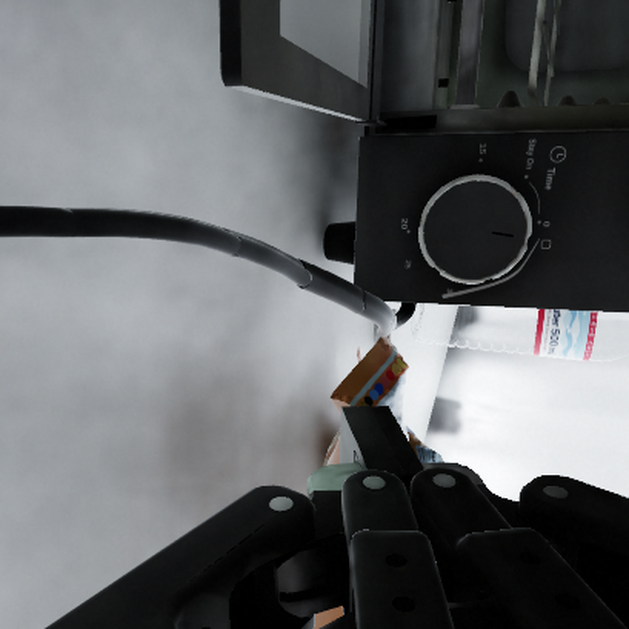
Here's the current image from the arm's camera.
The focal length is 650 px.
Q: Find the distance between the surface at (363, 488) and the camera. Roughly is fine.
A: Roughly 12 cm from the viewpoint.
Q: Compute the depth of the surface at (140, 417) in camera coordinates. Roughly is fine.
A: Roughly 17 cm from the viewpoint.
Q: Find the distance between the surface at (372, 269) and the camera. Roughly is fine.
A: Somewhere near 29 cm.
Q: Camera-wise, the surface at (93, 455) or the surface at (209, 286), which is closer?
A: I'd say the surface at (93, 455).
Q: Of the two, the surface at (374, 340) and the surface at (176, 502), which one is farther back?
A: The surface at (374, 340) is further away.
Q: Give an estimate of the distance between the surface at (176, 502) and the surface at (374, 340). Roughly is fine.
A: I get 25 cm.
